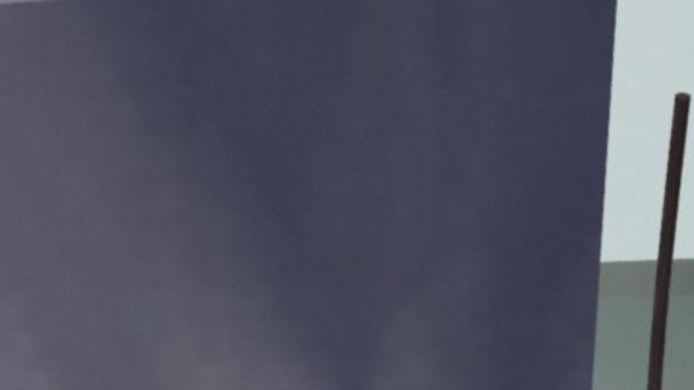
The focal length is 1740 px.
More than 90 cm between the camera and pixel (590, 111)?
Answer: Nope
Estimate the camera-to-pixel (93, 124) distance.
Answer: About 55.8 cm
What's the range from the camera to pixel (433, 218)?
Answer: About 57.7 cm
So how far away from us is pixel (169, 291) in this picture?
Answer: About 58.5 cm
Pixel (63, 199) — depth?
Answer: About 56.9 cm
